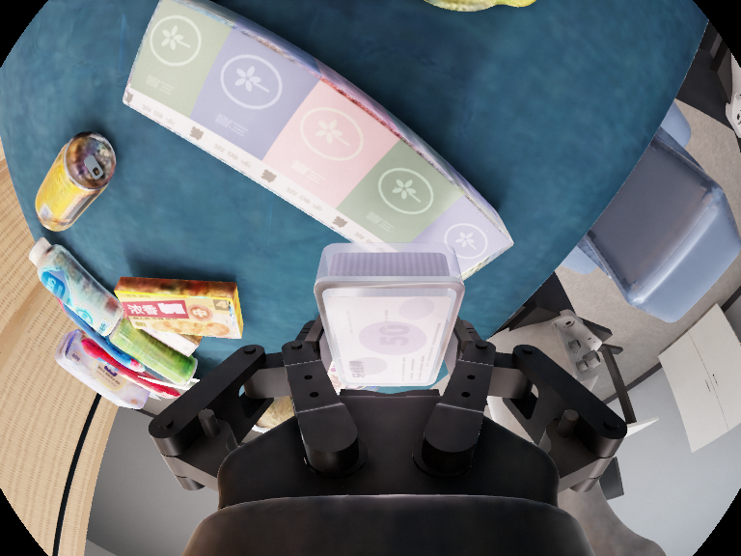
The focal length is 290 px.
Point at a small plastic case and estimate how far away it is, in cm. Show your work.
Position in the image: (380, 330)
Opposite edges: (320, 314), (458, 314)
Apparent span = 458 - 320 = 138 px
Real span: about 5.7 cm
Depth = focal length * real span / apparent span = 290 * 5.7 / 138 = 12.0 cm
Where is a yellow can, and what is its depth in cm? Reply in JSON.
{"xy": [85, 150], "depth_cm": 14.4}
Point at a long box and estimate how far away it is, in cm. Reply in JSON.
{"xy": [267, 91], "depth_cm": 12.5}
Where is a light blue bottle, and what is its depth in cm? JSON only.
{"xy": [103, 307], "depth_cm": 28.8}
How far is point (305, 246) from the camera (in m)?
0.25
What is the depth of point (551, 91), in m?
0.15
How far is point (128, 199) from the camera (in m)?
0.21
